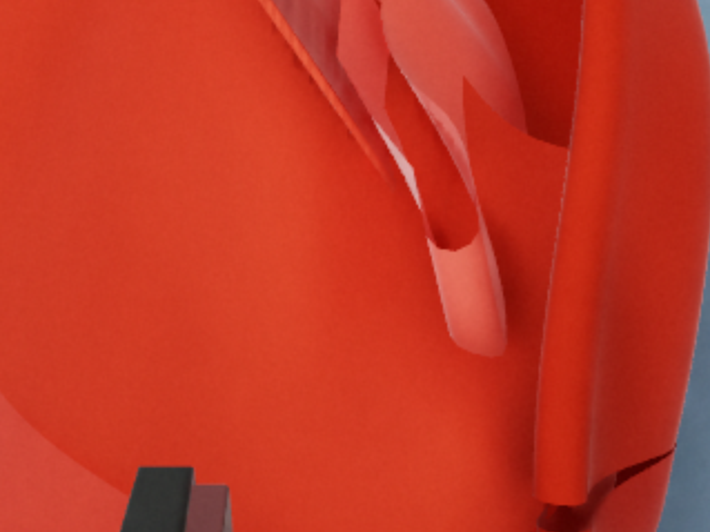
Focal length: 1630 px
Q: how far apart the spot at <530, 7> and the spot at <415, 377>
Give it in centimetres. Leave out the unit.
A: 7
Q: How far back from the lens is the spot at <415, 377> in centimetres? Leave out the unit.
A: 21
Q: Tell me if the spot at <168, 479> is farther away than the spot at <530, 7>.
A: no
